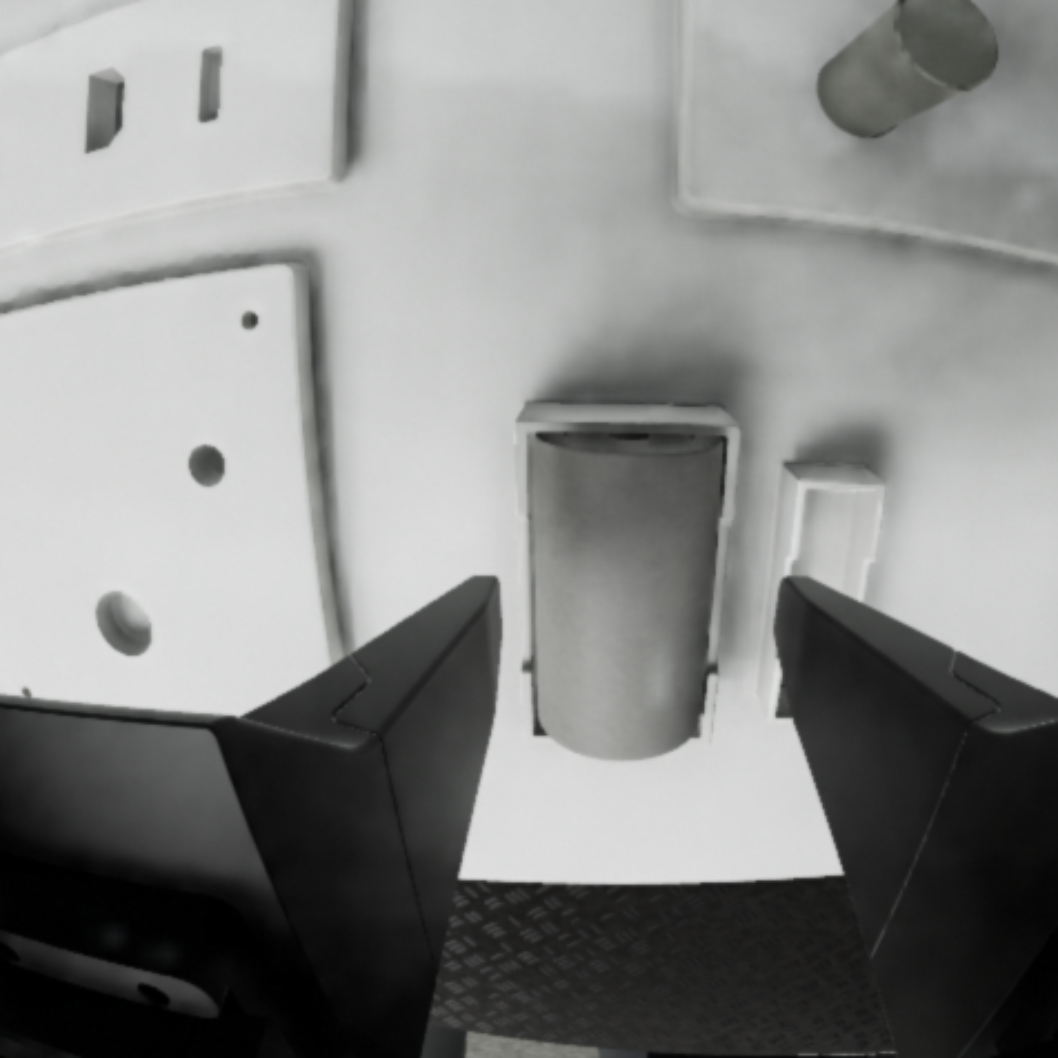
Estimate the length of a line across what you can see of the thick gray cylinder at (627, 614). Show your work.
Actual size ≈ 5.9 cm
Endpoints: (627, 433), (627, 760)
Apparent size = 760 - 433 = 327 px
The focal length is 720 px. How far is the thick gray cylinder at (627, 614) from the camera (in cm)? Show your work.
Depth = focal length × actual size / apparent size = 720 × 5.9 / 327 = 13.0 cm
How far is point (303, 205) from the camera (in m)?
0.122
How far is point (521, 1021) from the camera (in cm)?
22.7
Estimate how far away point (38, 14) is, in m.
0.097
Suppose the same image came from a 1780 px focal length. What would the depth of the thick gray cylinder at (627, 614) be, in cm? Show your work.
Depth = focal length × actual size / apparent size = 1780 × 5.9 / 327 = 32.1 cm
